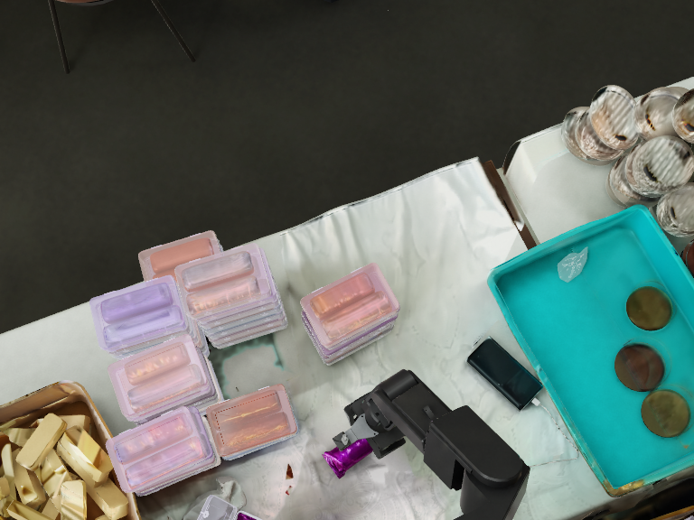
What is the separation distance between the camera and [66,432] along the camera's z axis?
211.7 centimetres

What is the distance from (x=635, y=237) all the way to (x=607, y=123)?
0.25 m

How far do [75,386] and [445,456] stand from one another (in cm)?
74.8

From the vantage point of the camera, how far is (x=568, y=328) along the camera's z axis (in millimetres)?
2222

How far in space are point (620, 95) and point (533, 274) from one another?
39.5 centimetres

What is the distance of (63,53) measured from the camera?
2951 millimetres

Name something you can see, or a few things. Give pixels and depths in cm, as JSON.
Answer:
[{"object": "round brown coaster", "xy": [666, 418], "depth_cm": 215.0}, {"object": "round wrapped pack", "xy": [655, 165], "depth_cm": 211.2}, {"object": "teal plastic tray", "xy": [572, 367], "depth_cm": 219.6}]

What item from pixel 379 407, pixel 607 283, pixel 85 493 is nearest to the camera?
pixel 379 407

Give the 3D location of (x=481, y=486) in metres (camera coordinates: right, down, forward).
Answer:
(0.209, 0.353, 1.741)

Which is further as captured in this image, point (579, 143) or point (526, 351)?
point (579, 143)

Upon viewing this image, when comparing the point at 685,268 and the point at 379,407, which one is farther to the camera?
the point at 685,268

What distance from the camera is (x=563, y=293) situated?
7.367 feet

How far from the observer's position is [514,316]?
7.337ft

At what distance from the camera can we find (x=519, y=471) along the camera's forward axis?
1742 mm

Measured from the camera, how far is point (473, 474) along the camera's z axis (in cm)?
175.1

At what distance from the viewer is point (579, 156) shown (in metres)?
2.33

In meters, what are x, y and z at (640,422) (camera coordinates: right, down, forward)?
(0.566, 0.315, 2.154)

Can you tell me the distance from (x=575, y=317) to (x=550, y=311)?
0.161 feet
